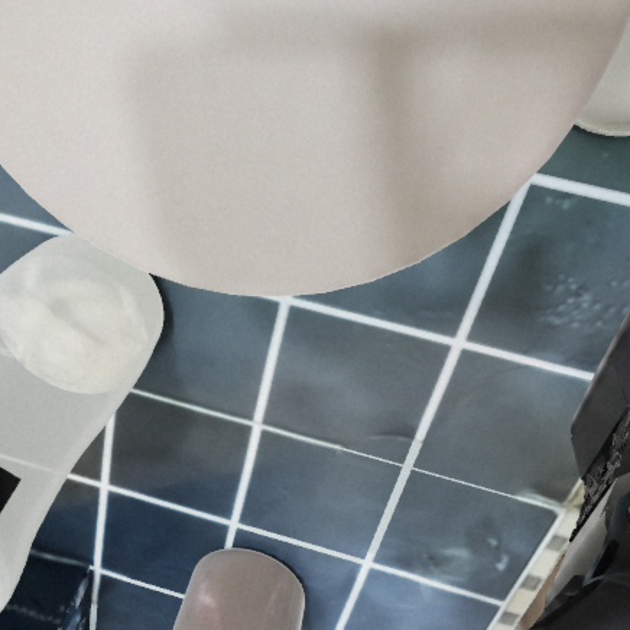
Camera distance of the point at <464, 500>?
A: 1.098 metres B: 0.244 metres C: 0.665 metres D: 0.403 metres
D
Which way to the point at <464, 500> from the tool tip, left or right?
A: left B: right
B
